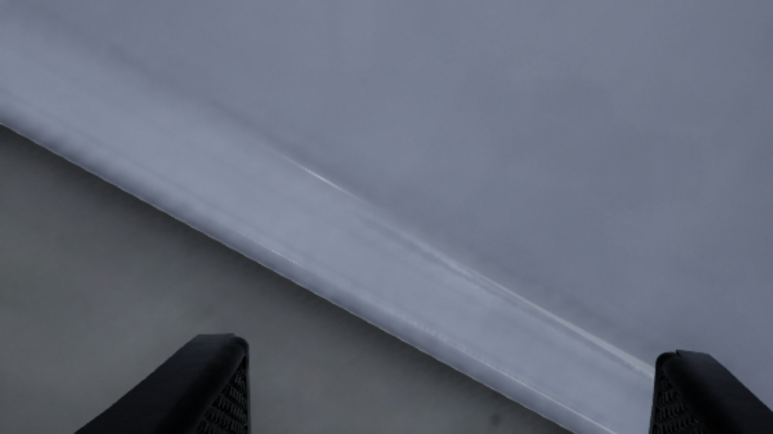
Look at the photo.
Is my end effector aligned on the spot at <618, 289> inside 2 in? Yes
If I wanted my jaws lined up with the spot at <614, 263>, how far would I slide sideways? A rough figure will do. Measured left/right from the fingertips, the spot at <614, 263> sits 1 in to the right.
In gripper-forward terms, how far away is the spot at <618, 289> from the tips? A rough figure will do. The spot at <618, 289> lies ahead of the gripper tips, along the gripper axis, by 2 in.
Please report the distance between the lens and the spot at <614, 263>. A rough figure will do. The estimated depth of the spot at <614, 263> from the camera is 7 in.
